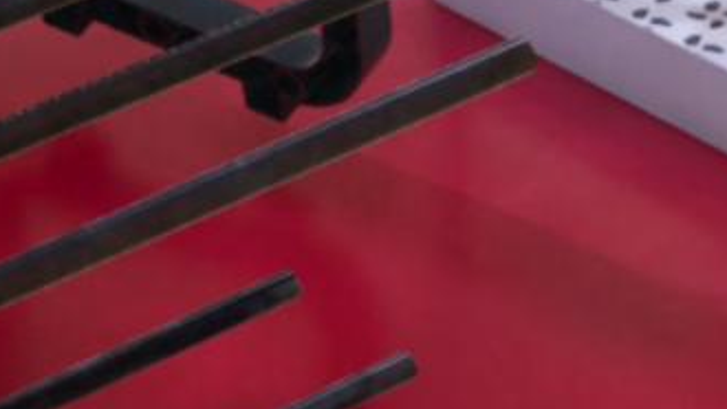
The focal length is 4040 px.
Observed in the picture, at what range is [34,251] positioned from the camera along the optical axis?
1.156m

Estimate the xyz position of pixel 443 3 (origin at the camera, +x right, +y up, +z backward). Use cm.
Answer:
(3.4, 8.5, -170.2)

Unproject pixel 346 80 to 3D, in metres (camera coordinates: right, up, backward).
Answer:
(-0.006, 0.048, -1.560)

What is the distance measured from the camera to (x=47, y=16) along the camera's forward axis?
1632 mm

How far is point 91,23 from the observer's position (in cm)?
162.9

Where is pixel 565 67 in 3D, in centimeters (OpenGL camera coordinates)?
(8.3, 5.7, -165.7)

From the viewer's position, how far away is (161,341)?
1392mm

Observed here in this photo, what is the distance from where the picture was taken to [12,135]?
1.215 metres

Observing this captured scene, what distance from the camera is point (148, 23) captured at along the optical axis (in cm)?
159.5

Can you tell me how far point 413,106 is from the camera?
1.225 metres

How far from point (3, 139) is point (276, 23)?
10.4 cm

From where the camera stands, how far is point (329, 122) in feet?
3.977

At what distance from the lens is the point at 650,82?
161.9 cm
